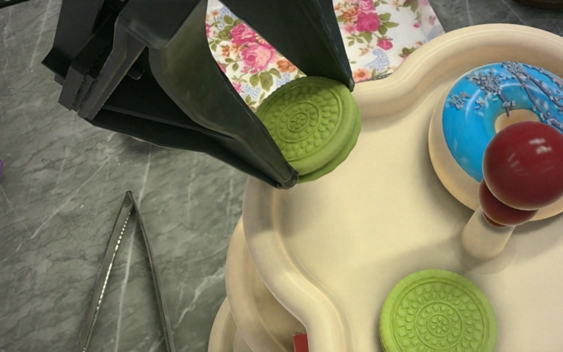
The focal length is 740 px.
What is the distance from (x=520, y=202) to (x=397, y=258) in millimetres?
82

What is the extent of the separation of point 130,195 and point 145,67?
37.2cm

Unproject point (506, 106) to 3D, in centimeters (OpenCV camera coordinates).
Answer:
(9.5, -2.9, 31.2)

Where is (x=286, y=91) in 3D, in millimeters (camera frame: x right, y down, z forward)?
(2, -34, 298)

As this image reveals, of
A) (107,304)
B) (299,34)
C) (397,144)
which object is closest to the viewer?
(299,34)

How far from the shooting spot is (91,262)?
23.21 inches

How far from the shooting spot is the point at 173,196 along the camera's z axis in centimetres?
61.5

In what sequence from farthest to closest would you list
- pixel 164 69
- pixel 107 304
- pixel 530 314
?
pixel 107 304, pixel 530 314, pixel 164 69

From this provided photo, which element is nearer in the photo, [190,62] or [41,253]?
[190,62]

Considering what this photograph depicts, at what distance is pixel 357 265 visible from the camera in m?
0.31

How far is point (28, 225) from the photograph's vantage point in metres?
0.61

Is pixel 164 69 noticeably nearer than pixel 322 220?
Yes

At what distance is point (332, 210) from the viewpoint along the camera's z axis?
1.057ft

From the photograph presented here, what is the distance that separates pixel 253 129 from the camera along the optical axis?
24.6 centimetres

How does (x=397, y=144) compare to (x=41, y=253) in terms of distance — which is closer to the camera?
(x=397, y=144)

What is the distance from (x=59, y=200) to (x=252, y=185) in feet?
1.16

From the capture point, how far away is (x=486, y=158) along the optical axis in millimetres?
245

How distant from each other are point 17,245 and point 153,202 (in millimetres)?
115

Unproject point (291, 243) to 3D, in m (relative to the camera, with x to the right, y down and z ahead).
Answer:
(0.004, 0.029, 0.315)

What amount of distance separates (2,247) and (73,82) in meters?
0.42

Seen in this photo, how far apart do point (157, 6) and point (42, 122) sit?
52.2cm

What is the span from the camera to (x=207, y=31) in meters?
0.70

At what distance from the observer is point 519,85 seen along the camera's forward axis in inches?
12.29
